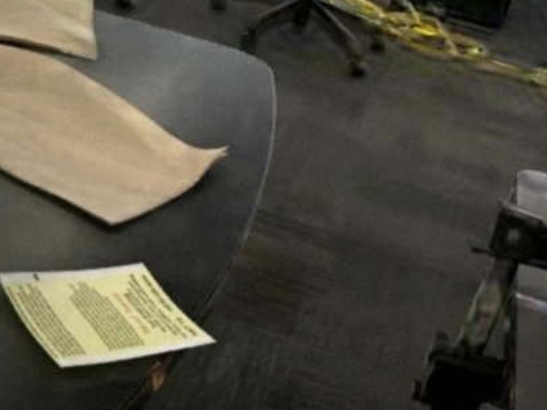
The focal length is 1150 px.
(1) The yellow packet located at x=117, y=315 further away than the tan paper located at x=22, y=107?
Solution: No.
(2) How far is the tan paper located at x=22, y=107 located from the yellow packet located at x=117, y=315? Round it.
Solution: 18 centimetres.
(3) Which of these is closer to the viewer: pixel x=211, y=150 or pixel x=528, y=184?
Solution: Pixel x=211, y=150.
(4) What's the extra depth of pixel x=305, y=378 beyond pixel x=41, y=179? Round it.
Solution: 176 centimetres.
(5) What's the depth of pixel x=540, y=372 in this frame? Round it.
Solution: 54 centimetres.
(6) What distance is pixel x=243, y=195 from the camera at? Round it.
Solution: 56 centimetres.
